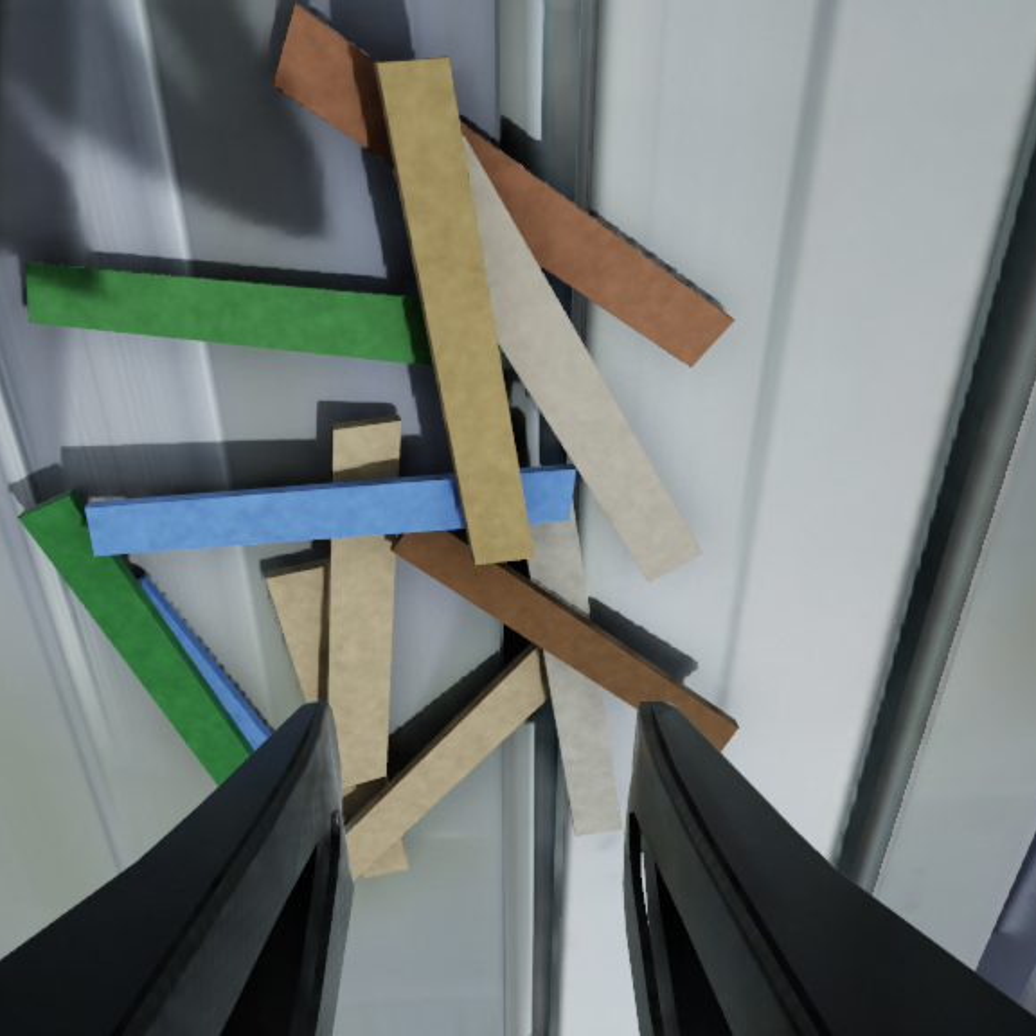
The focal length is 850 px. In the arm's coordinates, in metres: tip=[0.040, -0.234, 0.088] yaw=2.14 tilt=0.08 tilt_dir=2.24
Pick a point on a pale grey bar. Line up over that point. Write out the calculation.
Pale grey bar: pixel (594, 454)
Spot straight below the gripper: (452, 499)
Offset right in the image ~ 0.025 m
Offset up in the image ~ 0.006 m
Image right, in the arm's axes = (cos(yaw), sin(yaw)) = (cos(2.14), sin(2.14)) = (-0.539, 0.842)
Image up, in the arm's axes = (-sin(yaw), cos(yaw)) = (-0.842, -0.539)
Move = offset right * image right + offset up * image up = 0.025 * (-0.539, 0.842) + 0.006 * (-0.842, -0.539) = (-0.019, 0.018) m
Target = tip + move = (0.040, -0.234) + (-0.019, 0.018) = (0.021, -0.216) m
Length of the move = sqrt((-0.019)**2 + 0.018**2) = 0.026 m
Lined up before the move (within 0.02 m)? 0.026 >= 0.02, so no
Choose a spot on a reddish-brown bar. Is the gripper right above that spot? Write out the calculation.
Reddish-brown bar: pixel (562, 227)
Spot straight below the gripper: (452, 499)
Offset right in the image ~ 0.020 m
Offset up in the image ~ 0.046 m
Image right, in the arm's axes = (cos(yaw), sin(yaw)) = (cos(2.14), sin(2.14)) = (-0.539, 0.842)
Image up, in the arm's axes = (-sin(yaw), cos(yaw)) = (-0.842, -0.539)
Move = offset right * image right + offset up * image up = 0.020 * (-0.539, 0.842) + 0.046 * (-0.842, -0.539) = (-0.050, -0.008) m
Target = tip + move = (0.040, -0.234) + (-0.050, -0.008) = (-0.010, -0.242) m
Length of the move = sqrt((-0.050)**2 + (-0.008)**2) = 0.051 m
Lined up (within 0.02 m)? 0.051 >= 0.02, so no
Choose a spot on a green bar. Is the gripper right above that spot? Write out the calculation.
Green bar: pixel (56, 288)
Spot straight below the gripper: (452, 499)
Offset right in the image ~ -0.062 m
Offset up in the image ~ 0.040 m
Image right, in the arm's axes = (cos(yaw), sin(yaw)) = (cos(2.14), sin(2.14)) = (-0.539, 0.842)
Image up, in the arm's axes = (-sin(yaw), cos(yaw)) = (-0.842, -0.539)
Move = offset right * image right + offset up * image up = -0.062 * (-0.539, 0.842) + 0.040 * (-0.842, -0.539) = (0.000, -0.074) m
Target = tip + move = (0.040, -0.234) + (0.000, -0.074) = (0.040, -0.308) m
Length of the move = sqrt(0.000**2 + (-0.074)**2) = 0.074 m
Lined up (within 0.02 m)? 0.074 >= 0.02, so no
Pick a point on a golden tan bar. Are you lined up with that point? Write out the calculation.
Golden tan bar: pixel (461, 369)
Spot straight below the gripper: (452, 499)
Offset right in the image ~ 0.002 m
Offset up in the image ~ 0.025 m
Image right, in the arm's axes = (cos(yaw), sin(yaw)) = (cos(2.14), sin(2.14)) = (-0.539, 0.842)
Image up, in the arm's axes = (-sin(yaw), cos(yaw)) = (-0.842, -0.539)
Move = offset right * image right + offset up * image up = 0.002 * (-0.539, 0.842) + 0.025 * (-0.842, -0.539) = (-0.022, -0.012) m
Target = tip + move = (0.040, -0.234) + (-0.022, -0.012) = (0.018, -0.246) m
Length of the move = sqrt((-0.022)**2 + (-0.012)**2) = 0.025 m
Lined up (within 0.02 m)? 0.025 >= 0.02, so no
